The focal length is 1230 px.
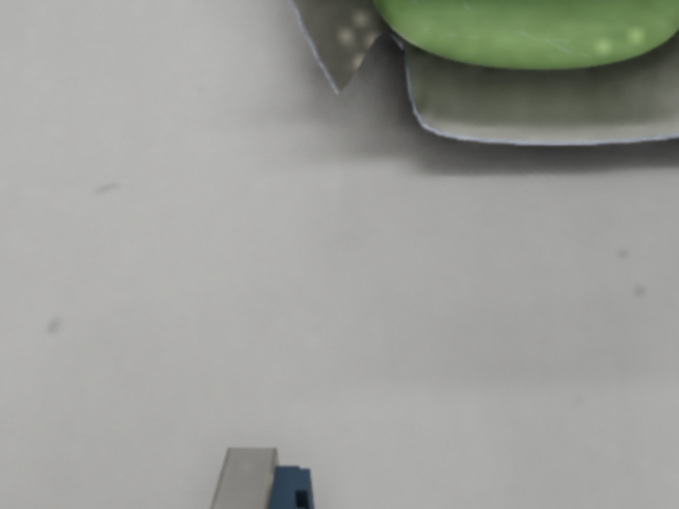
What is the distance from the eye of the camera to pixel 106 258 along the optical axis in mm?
172

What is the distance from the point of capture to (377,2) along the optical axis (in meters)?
0.175

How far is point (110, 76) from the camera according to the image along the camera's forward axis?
0.624ft

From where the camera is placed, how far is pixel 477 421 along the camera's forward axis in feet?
0.506

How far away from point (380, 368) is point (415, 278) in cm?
1.4

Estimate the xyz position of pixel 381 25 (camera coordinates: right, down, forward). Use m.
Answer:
(0.006, -0.034, 0.182)

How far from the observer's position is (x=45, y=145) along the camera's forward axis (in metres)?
0.184

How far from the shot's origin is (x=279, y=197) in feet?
0.576

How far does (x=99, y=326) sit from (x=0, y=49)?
0.054 metres

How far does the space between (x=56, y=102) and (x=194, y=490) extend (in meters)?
0.067

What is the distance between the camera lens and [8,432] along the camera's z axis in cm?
15.9

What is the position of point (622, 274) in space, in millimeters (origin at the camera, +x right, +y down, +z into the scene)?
(38, 3, 164)

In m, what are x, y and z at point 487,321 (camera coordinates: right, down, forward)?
(0.020, 0.009, 0.162)

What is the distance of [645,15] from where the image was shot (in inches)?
6.59

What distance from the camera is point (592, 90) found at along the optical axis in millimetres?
176
